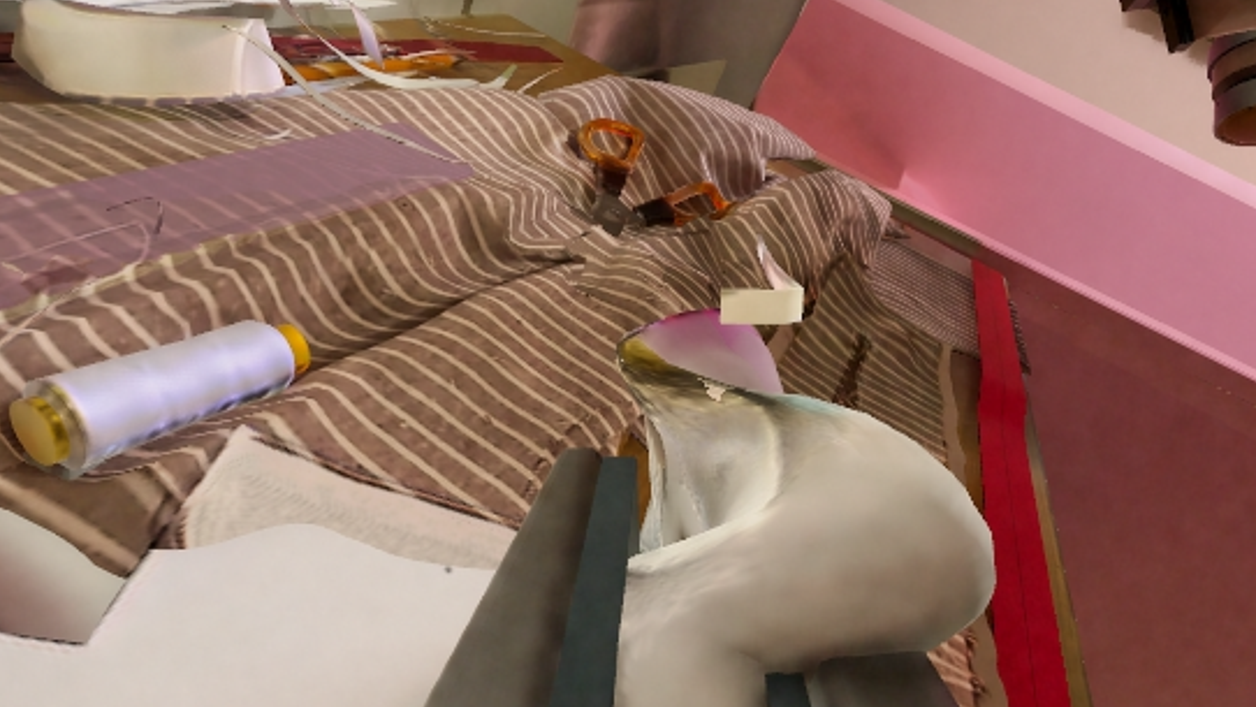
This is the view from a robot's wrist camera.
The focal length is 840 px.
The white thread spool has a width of 0.7 in.
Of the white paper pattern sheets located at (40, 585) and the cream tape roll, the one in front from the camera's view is the white paper pattern sheets.
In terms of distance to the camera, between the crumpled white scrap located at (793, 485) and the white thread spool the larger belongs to the white thread spool.
